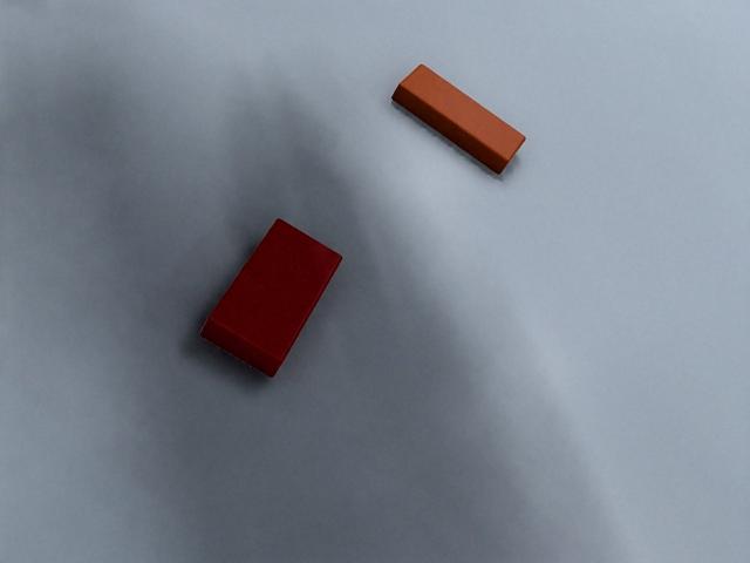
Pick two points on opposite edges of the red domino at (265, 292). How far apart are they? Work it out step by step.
Real size ≈ 1.9 cm
Edges: (237, 275), (308, 318)
Size in the image = √((308 - 237)² + (318 - 275)²) = 83 px
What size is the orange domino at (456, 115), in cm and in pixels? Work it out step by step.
Real size ≈ 4.3 cm
Edges: (404, 79), (513, 156)
Size in the image = √((513 - 404)² + (156 - 79)²) = 133 px
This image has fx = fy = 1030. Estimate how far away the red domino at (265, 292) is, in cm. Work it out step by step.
Depth = focal length · real size / size in the image = 1030 · 1.9 / 83 = 23.6 cm
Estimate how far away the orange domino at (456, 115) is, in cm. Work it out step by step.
Depth = focal length · real size / size in the image = 1030 · 4.3 / 133 = 33.3 cm
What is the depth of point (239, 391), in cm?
22.9
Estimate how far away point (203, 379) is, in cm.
22.6
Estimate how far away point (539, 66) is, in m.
0.393
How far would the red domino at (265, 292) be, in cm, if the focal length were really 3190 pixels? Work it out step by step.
Depth = focal length · real size / size in the image = 3190 · 1.9 / 83 = 73.0 cm
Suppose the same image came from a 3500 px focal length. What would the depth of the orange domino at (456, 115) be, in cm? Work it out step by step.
Depth = focal length · real size / size in the image = 3500 · 4.3 / 133 = 113.2 cm
